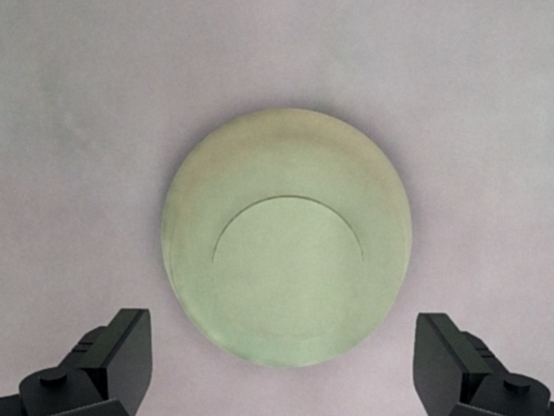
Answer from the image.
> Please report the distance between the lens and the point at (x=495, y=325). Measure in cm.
Roughly 26.7 centimeters.
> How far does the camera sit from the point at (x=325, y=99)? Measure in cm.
Roughly 24.8 centimeters.
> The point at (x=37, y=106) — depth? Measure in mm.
Roughly 248 millimeters.
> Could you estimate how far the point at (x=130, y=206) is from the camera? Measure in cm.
Roughly 25.6 centimeters.
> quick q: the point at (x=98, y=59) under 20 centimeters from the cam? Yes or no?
No.
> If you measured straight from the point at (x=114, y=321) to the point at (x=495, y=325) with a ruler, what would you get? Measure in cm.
Roughly 19.9 centimeters.
